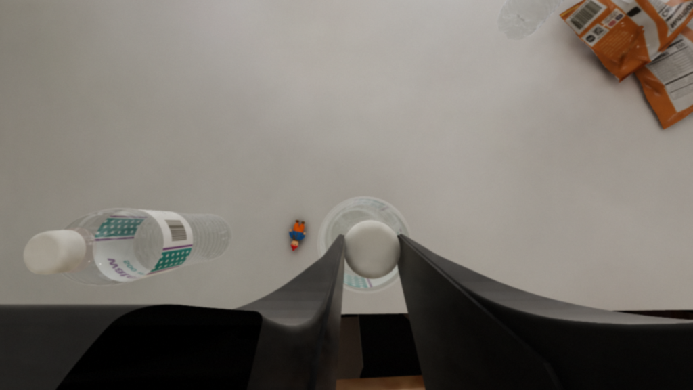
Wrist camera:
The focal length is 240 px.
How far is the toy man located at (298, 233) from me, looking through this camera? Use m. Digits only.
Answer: 0.339
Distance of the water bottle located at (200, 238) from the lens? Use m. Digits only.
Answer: 0.267
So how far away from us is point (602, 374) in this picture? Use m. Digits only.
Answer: 0.029
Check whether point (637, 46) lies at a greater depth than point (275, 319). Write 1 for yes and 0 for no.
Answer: 1
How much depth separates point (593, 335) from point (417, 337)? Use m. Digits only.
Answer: 0.065
